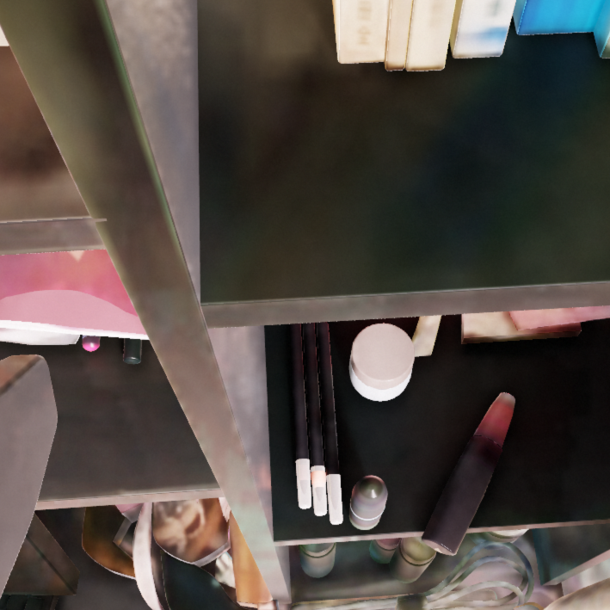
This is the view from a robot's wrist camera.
What's the range from the camera to the makeup pencil seen at (300, 422) (inches)? Roughly is fine. Answer in JSON.
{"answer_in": 21}
How much distance lies between the spot at (570, 321) and the spot at (370, 484), point to point (inches)? Roughly is fine. Answer in JSON.
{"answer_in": 8}
How far back from the lens is the spot at (570, 321) (inches)? Roughly is fine. Answer in JSON.
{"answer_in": 22}
Which is closer to the camera if you compare the spot at (370, 484) and the spot at (23, 550)? Answer in JSON.
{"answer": "spot at (370, 484)"}
What's the camera's distance to the spot at (46, 316) (inches)? Roughly is fine. Answer in JSON.
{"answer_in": 15}
